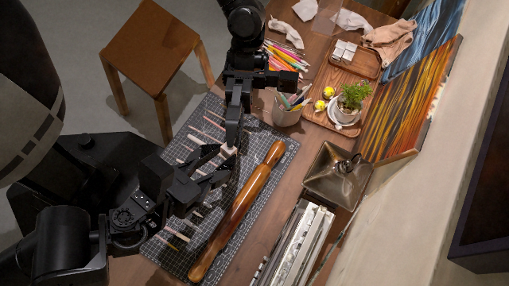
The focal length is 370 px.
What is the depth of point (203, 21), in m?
2.062
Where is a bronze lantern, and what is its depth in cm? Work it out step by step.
Location: (337, 179)
Edges: (309, 167), (362, 191)
Size in pixels = √((362 - 309)² + (191 - 167)²) = 58 px
True size ≈ 12.2 cm
Depth = focal length × true size / size in pixels = 370 × 12.2 / 58 = 77.8 cm
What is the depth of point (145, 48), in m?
1.451
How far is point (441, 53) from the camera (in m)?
0.824
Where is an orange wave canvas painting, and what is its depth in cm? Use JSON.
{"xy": [417, 86], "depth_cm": 83.5}
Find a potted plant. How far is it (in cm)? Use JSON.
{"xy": [351, 100], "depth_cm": 99.6}
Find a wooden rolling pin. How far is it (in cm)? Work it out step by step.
Location: (228, 222)
Edges: (191, 281), (282, 140)
Size in pixels = √((282 - 191)² + (281 - 140)²) = 168 px
True size ≈ 40.0 cm
Depth = focal length × true size / size in pixels = 370 × 40.0 / 168 = 88.1 cm
